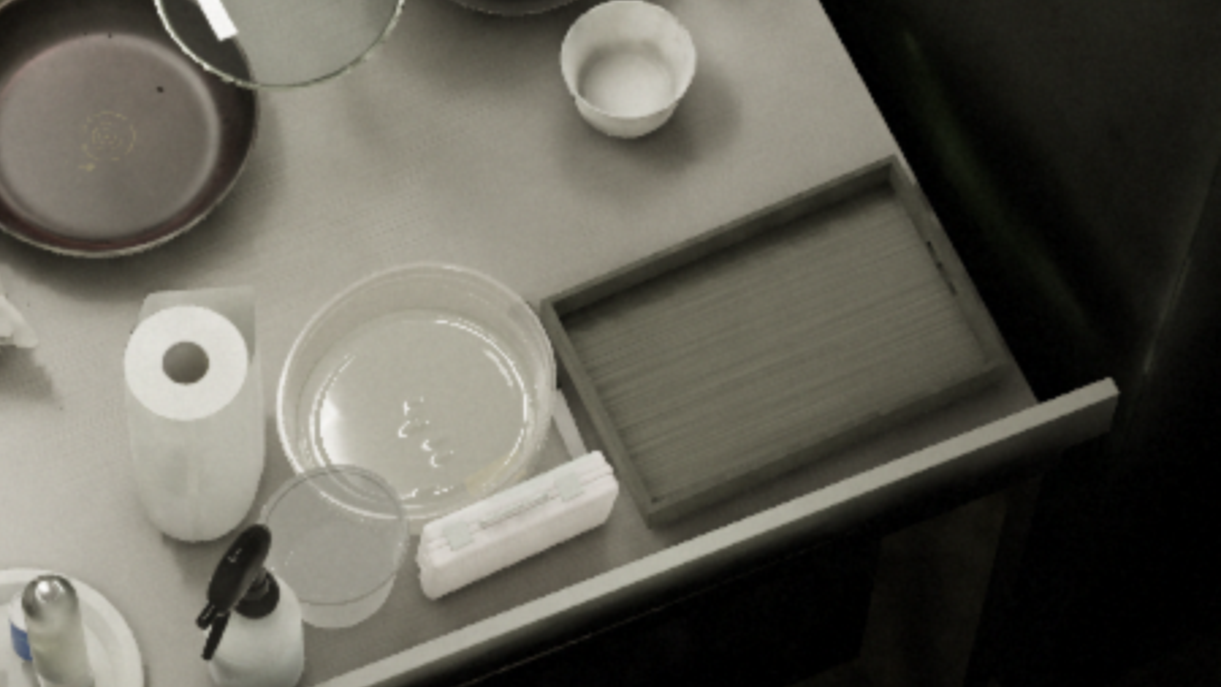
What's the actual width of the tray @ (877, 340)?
0.25 m
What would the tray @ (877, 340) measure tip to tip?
0.39 m
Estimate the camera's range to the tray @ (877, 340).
4.56 m
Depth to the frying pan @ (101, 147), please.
4.68 m
